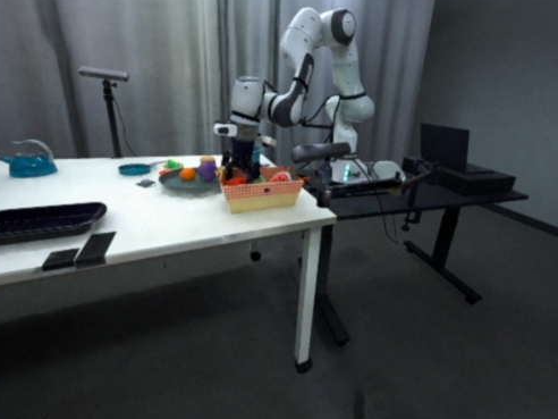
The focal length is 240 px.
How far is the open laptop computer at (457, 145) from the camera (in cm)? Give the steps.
Actual span ≈ 23.7 cm
Edge pixels: (454, 170), (460, 128)
Apparent span = sqrt((460 - 454)^2 + (170 - 128)^2) = 42 px
Depth = focal length * actual span / apparent span = 240 * 23.7 / 42 = 135.4 cm
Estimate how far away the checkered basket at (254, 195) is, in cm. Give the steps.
Actual span ≈ 25.4 cm
Edge pixels: (222, 190), (301, 188)
Apparent span = sqrt((301 - 222)^2 + (190 - 188)^2) = 79 px
Depth = focal length * actual span / apparent span = 240 * 25.4 / 79 = 77.2 cm
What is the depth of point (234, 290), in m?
1.459
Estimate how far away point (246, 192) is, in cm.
74.7
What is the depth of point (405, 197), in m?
1.153
